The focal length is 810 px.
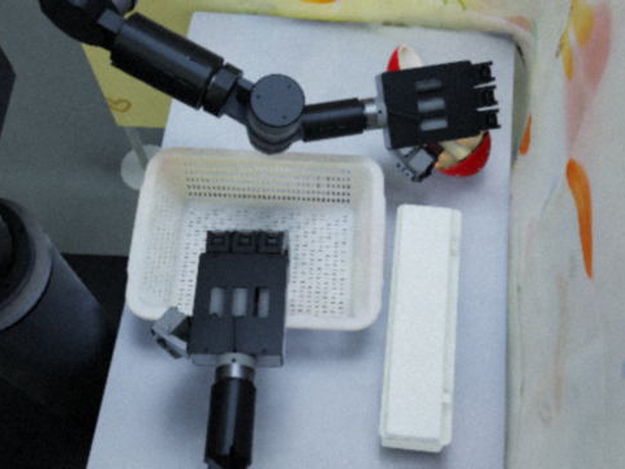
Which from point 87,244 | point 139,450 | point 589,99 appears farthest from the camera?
point 87,244

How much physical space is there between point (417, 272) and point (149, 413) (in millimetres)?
428

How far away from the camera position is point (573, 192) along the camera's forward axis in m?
0.820

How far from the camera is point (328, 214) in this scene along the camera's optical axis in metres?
1.266

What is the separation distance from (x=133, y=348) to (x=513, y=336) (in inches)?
21.66

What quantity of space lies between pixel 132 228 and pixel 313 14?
899mm

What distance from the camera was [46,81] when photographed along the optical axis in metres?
2.296

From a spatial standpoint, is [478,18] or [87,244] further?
[87,244]

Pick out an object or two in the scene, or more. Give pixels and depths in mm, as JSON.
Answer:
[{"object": "white basket", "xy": [361, 298], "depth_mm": 1144}, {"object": "long white box", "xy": [423, 323], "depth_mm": 1097}]

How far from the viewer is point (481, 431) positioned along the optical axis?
112.1cm

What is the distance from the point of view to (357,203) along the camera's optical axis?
49.19 inches

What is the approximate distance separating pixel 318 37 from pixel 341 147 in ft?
0.754

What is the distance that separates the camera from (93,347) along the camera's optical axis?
116.2 cm

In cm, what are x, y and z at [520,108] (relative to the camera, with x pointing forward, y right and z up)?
(146.7, 38.0, 23.0)

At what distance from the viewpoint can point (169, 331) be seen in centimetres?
91.6

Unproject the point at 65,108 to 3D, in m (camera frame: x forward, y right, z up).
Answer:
(2.255, -0.685, 0.349)

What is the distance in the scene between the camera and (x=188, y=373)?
1.168 m

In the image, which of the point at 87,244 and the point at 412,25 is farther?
the point at 87,244
